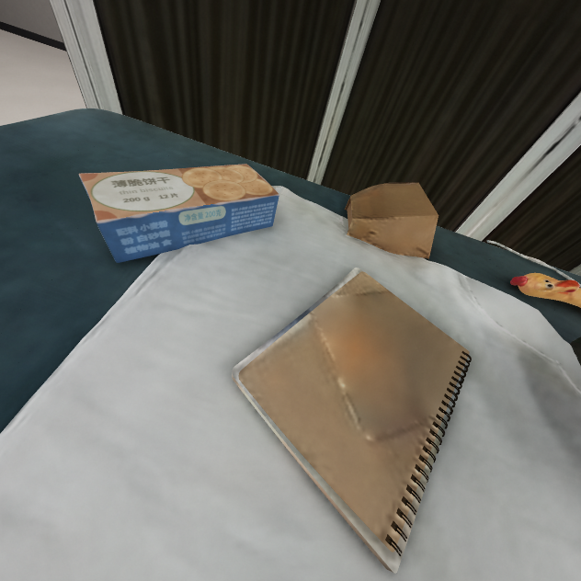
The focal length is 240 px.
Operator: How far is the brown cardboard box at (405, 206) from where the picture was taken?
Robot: 14.8 inches
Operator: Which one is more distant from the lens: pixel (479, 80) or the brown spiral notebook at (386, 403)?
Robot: pixel (479, 80)
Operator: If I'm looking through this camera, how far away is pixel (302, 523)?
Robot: 6.0 inches
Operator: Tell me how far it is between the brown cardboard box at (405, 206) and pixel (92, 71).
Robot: 27.6 inches
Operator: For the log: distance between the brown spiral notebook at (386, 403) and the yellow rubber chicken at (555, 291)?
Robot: 14.4 inches
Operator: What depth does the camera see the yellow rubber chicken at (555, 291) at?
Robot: 14.2 inches
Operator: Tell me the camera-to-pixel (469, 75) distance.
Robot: 19.6 inches
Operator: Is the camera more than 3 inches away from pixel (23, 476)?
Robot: yes
